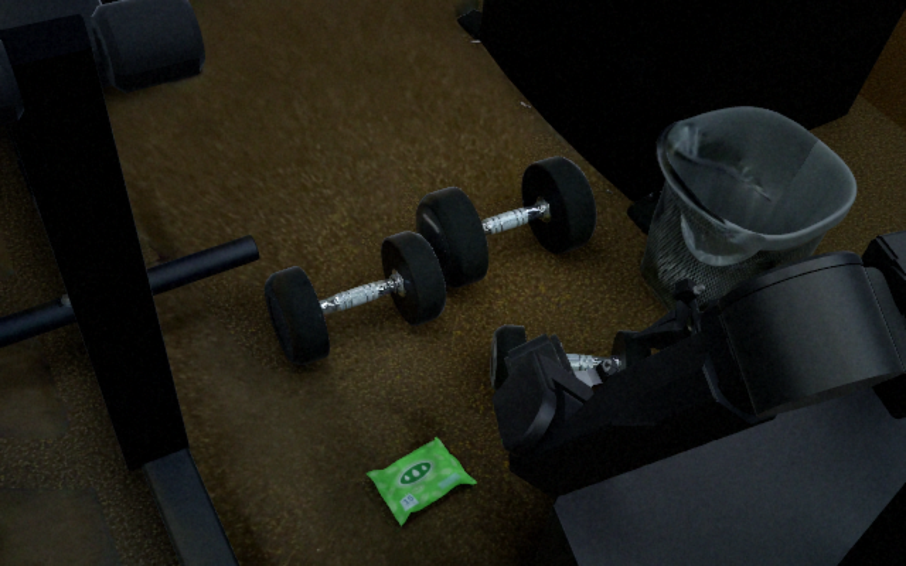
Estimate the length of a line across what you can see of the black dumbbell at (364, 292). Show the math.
Actual size ≈ 28.3 cm
Edge pixels: (271, 324), (440, 268)
Size in the image = √((440 − 271)² + (324 − 268)²) = 178 px
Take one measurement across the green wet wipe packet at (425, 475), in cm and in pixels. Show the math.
Actual size ≈ 12.3 cm
Edge pixels: (384, 499), (455, 458)
Size in the image = √((455 − 384)² + (499 − 458)²) = 82 px
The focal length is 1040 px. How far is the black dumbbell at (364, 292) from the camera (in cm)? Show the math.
Depth = focal length × actual size ÷ size in the image = 1040 × 28.3 ÷ 178 = 165.3 cm
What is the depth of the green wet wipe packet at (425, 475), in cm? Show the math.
Depth = focal length × actual size ÷ size in the image = 1040 × 12.3 ÷ 82 = 156.0 cm
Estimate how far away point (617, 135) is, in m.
1.907
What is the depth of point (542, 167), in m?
1.786
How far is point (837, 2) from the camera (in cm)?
178.6
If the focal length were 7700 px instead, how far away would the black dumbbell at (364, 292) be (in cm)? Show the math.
Depth = focal length × actual size ÷ size in the image = 7700 × 28.3 ÷ 178 = 1224.2 cm
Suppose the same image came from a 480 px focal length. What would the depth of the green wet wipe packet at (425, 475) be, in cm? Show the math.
Depth = focal length × actual size ÷ size in the image = 480 × 12.3 ÷ 82 = 72.0 cm
